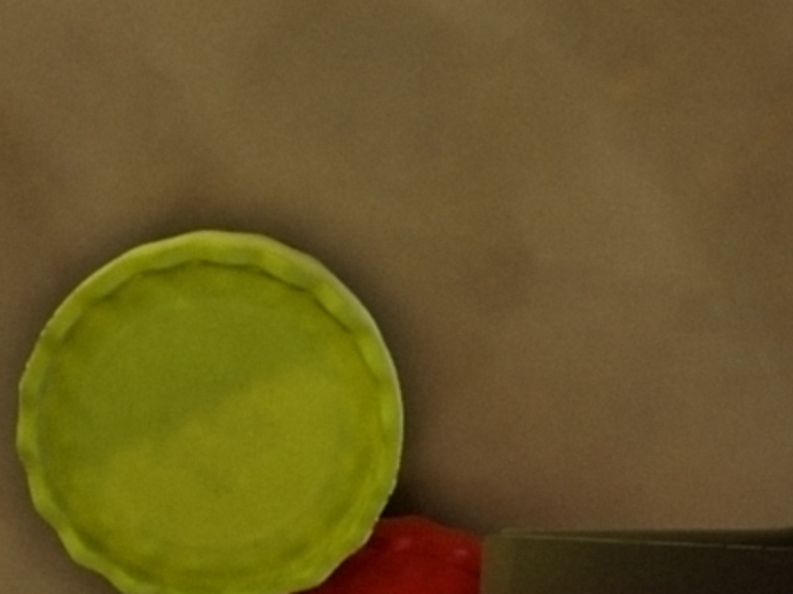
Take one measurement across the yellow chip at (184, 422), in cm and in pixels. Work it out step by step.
Physical size ~ 3.2 cm
Endpoints: (18, 422), (402, 422)
Apparent size = 402 - 18 = 384 px
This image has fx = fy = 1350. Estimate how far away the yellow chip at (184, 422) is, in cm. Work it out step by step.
Distance from the camera = focal length * physical size / apparent size = 1350 * 3.2 / 384 = 11.2 cm
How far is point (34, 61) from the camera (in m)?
0.124
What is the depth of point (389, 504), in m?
0.131
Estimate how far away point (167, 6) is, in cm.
12.3
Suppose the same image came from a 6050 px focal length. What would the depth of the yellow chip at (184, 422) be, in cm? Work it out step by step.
Distance from the camera = focal length * physical size / apparent size = 6050 * 3.2 / 384 = 50.4 cm
